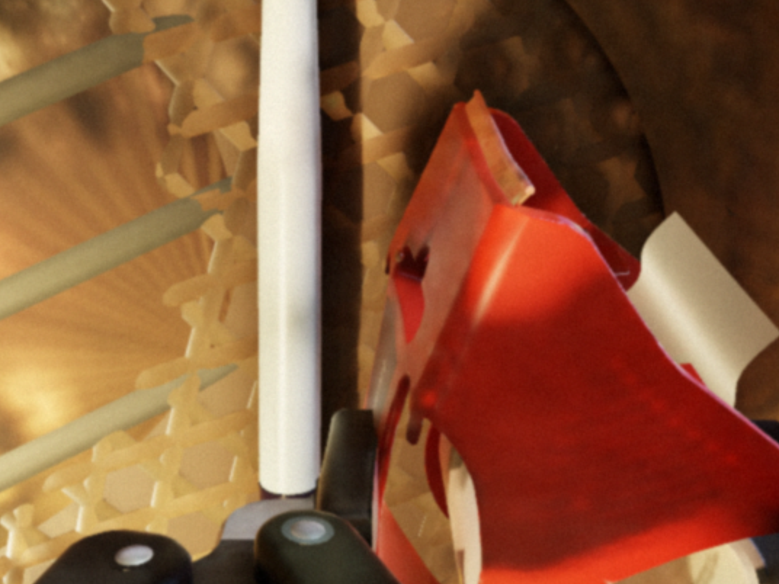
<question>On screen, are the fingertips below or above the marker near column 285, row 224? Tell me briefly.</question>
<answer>The fingertips appear below the marker near column 285, row 224 in the image.</answer>
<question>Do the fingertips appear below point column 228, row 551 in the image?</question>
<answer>No.</answer>
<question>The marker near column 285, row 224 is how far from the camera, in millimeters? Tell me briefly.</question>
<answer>Along the camera's viewing axis, the marker near column 285, row 224 is 170 millimeters out.</answer>
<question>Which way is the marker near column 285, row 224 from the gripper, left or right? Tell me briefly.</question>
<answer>For alignment with the marker near column 285, row 224, the direction of travel is left.</answer>
